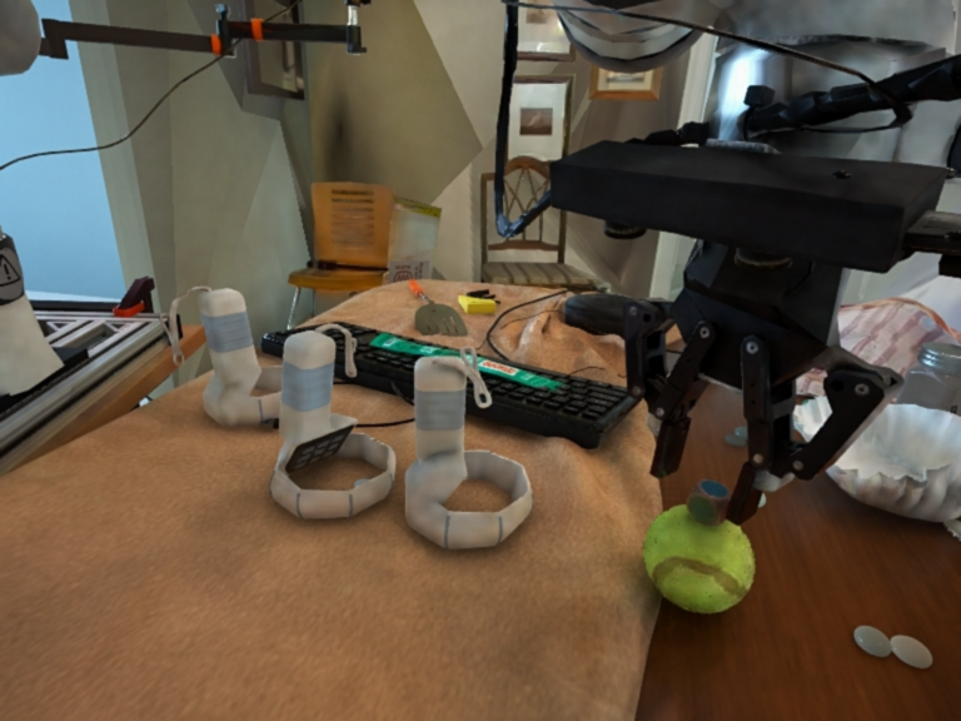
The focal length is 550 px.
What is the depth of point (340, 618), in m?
0.317
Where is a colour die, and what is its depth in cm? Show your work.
Position in the image: (712, 500)
Endpoints: (702, 524), (713, 480)
Span in pixels = √((713 - 702)² + (524 - 480)²) = 45 px
Actual span ≈ 2.6 cm
Depth = focal length × actual span / span in pixels = 550 × 2.6 / 45 = 31.8 cm
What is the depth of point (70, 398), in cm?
58.4
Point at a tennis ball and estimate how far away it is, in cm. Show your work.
Position in the image: (690, 581)
Endpoints: (680, 608), (711, 527)
Span in pixels = √((711 - 680)² + (608 - 527)²) = 87 px
Actual span ≈ 5.3 cm
Depth = focal length × actual span / span in pixels = 550 × 5.3 / 87 = 33.5 cm
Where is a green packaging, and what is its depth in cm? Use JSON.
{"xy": [534, 378], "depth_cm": 57.5}
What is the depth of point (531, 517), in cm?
41.2
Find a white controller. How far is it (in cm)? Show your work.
Position in the image: (432, 478)
Endpoints: (433, 356), (479, 546)
Span in pixels = √((479 - 433)² + (546 - 356)²) = 195 px
Actual span ≈ 13.2 cm
Depth = focal length × actual span / span in pixels = 550 × 13.2 / 195 = 37.2 cm
